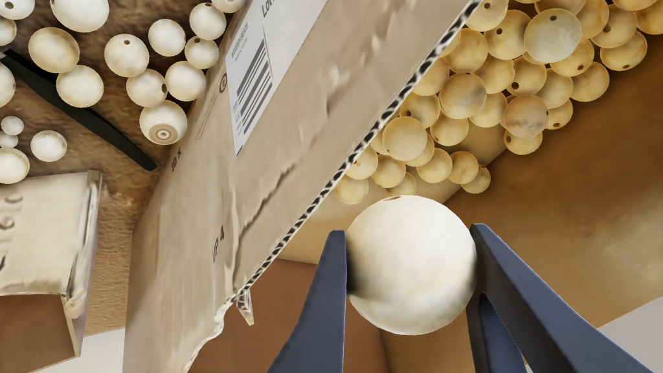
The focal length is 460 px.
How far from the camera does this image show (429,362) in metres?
0.410

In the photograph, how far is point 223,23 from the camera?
0.847 feet

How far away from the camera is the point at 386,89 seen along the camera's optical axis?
123mm

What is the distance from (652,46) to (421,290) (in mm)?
337

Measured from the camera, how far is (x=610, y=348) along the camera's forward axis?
0.066 metres

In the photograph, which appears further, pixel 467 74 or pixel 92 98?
pixel 467 74

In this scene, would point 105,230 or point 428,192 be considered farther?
point 428,192

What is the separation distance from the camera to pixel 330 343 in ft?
0.232

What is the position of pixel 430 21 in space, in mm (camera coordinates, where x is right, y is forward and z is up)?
(24, 113, 40)

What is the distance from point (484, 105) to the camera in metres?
0.328

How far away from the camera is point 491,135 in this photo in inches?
15.27

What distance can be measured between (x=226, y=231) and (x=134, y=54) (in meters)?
0.127

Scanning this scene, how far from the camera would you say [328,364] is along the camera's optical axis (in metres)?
0.067

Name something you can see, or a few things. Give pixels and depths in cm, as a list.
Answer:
- black tweezers (114, 136): 31.6 cm
- pale bead (408, 133): 30.0 cm
- extra large bead (414, 248): 9.0 cm
- medium bead (169, 32): 25.5 cm

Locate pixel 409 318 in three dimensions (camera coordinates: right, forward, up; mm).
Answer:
(16, 92, -26)

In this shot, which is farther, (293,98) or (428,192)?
(428,192)

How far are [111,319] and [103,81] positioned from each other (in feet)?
1.041

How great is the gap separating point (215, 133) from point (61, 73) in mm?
101
